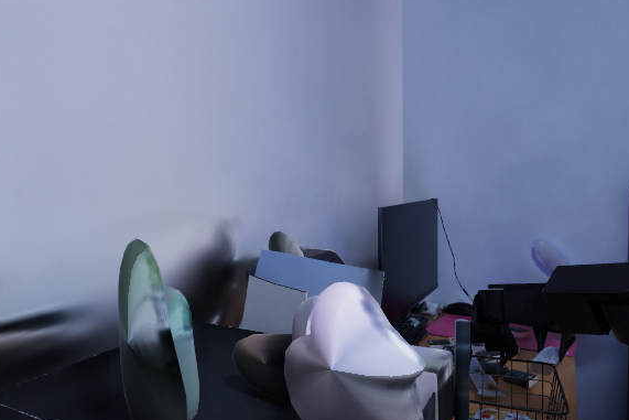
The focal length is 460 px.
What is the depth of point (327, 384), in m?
0.406
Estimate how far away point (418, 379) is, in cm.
49.0
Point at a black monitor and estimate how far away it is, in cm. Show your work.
Location: (409, 228)
Edges: (407, 202), (408, 311)
Span in pixels = sqrt((408 - 407)^2 + (311 - 202)^2) = 109 px
Physical span: about 32.9 cm
Distance from the camera = focal length * physical span / span in pixels = 460 * 32.9 / 109 = 138.8 cm
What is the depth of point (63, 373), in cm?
56.1
